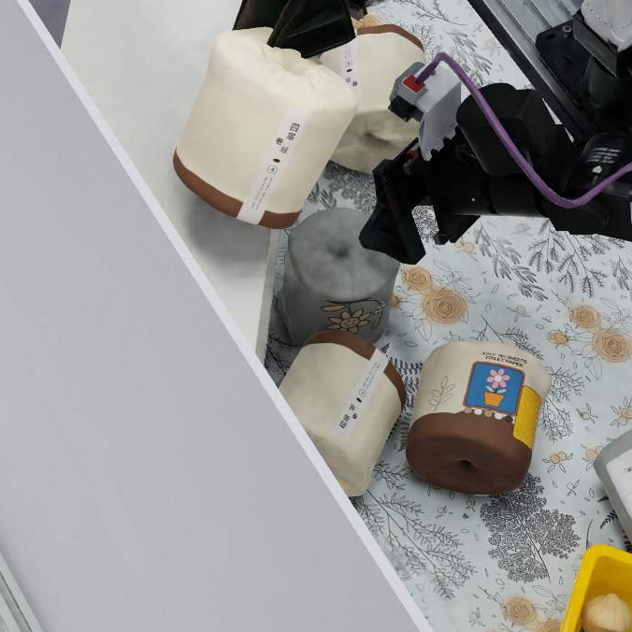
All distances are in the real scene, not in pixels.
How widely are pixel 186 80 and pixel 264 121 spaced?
216 millimetres

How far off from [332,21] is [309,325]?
457 mm

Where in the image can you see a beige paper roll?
[228, 157]

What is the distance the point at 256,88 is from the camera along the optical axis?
1470 mm

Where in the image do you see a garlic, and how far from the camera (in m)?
(606,624), 1.772 m

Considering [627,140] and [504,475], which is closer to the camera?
[627,140]

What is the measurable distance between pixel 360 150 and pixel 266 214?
0.524 metres

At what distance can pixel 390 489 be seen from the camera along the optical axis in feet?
6.156

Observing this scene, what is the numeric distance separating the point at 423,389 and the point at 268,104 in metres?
0.462

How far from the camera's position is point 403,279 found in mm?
2004

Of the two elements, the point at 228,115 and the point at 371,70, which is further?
the point at 371,70

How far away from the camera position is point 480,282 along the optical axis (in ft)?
6.588

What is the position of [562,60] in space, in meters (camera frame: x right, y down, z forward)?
(0.267, -0.277, 2.145)

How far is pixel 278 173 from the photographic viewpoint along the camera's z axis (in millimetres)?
1499

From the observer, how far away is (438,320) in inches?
77.99

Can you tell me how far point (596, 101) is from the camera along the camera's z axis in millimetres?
2107

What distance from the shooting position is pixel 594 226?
5.468ft

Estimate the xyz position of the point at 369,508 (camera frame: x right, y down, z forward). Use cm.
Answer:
(5.1, 18.3, 186.4)

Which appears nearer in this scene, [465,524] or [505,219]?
[465,524]
